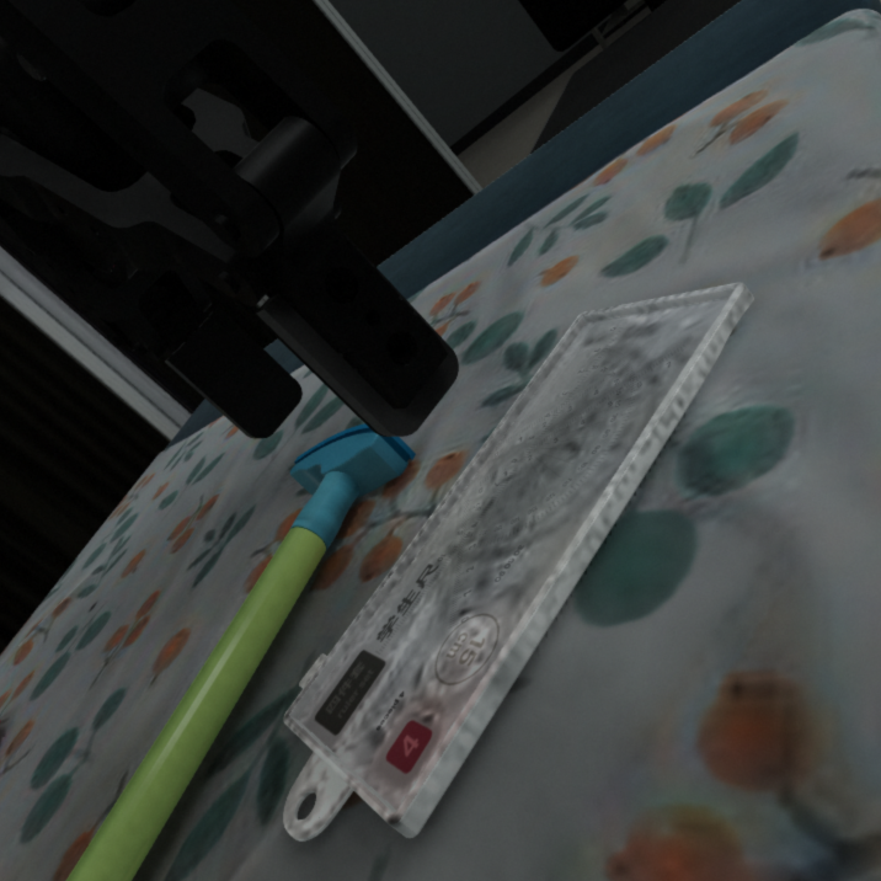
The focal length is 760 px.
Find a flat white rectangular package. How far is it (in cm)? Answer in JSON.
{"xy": [481, 592], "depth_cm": 20.6}
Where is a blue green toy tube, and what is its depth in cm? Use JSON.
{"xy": [316, 469], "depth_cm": 34.6}
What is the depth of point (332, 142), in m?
0.115
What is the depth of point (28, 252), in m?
0.216
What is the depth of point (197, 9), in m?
0.109
